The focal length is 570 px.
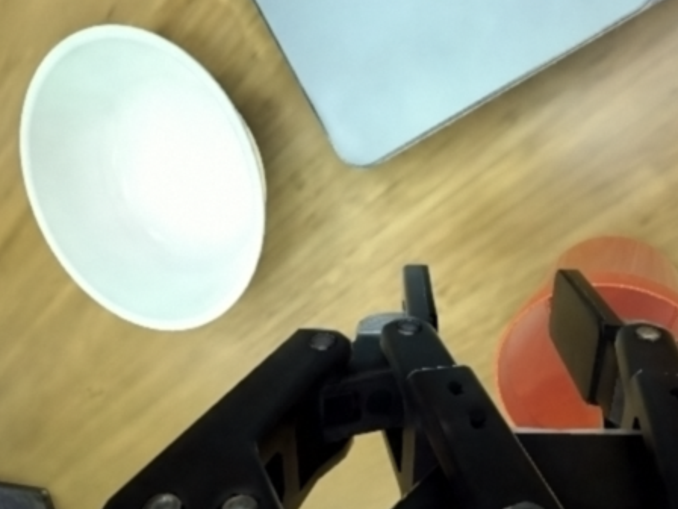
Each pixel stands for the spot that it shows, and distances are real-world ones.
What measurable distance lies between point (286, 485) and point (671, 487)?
63 mm

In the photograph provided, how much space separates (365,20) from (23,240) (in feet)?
1.032

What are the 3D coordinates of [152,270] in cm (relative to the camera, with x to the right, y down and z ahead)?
(-11.2, 1.0, 35.1)

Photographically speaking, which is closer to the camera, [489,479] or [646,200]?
[489,479]

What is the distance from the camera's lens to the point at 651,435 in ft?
0.280

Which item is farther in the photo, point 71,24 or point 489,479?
point 71,24

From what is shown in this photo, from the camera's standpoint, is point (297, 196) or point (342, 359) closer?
point (342, 359)

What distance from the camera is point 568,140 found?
0.247 m

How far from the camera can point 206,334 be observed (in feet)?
1.242

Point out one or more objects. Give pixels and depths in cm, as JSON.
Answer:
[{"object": "white bowl", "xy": [173, 164], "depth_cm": 34.2}]

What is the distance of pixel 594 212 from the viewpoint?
0.825 ft

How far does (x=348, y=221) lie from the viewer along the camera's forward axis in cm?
30.8

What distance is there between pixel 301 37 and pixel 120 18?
0.135m

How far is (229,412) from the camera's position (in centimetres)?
9.8

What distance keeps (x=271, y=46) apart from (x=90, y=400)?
1.022 feet

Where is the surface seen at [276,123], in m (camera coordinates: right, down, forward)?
(-0.033, -0.070, 0.309)

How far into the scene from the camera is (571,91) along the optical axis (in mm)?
241

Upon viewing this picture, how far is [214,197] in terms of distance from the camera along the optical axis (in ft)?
1.104
